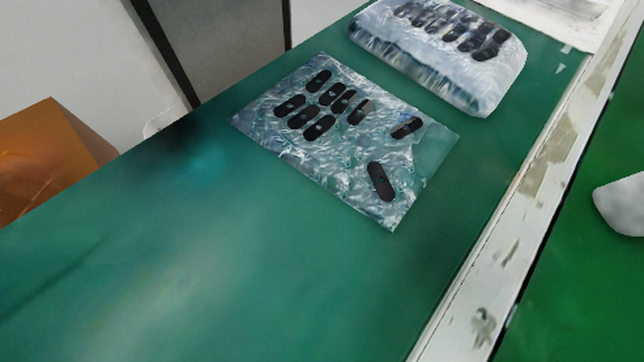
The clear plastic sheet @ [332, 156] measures 0.196 metres across.
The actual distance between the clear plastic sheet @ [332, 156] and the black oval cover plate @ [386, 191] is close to 0.061 metres.
